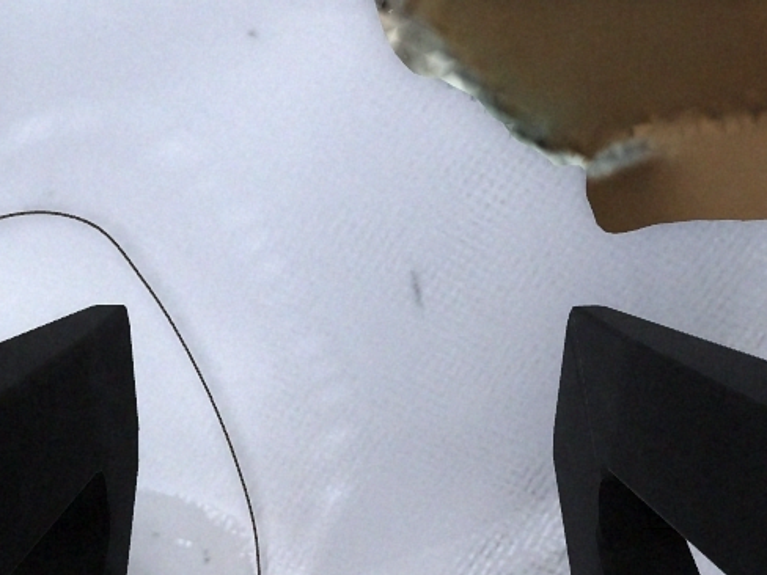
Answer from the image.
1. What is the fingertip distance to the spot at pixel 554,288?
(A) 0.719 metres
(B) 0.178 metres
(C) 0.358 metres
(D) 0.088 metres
(D)
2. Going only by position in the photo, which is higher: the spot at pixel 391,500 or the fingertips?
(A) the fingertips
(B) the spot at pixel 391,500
(A)
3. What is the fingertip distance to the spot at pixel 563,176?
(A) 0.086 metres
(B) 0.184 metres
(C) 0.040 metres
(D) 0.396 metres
(A)
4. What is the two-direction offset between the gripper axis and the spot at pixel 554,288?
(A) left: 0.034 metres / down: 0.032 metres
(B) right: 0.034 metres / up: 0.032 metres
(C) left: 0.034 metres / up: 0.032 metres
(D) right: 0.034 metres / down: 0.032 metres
(D)
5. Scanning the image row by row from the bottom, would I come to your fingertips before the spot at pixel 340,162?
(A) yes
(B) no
(A)
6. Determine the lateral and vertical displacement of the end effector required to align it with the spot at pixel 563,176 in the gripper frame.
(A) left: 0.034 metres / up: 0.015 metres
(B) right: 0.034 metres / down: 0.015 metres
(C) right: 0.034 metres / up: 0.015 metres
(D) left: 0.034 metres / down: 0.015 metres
(B)
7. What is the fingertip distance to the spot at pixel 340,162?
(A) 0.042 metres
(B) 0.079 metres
(B)
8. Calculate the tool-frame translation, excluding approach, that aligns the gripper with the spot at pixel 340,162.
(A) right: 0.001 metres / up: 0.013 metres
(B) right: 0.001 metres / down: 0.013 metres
(B)
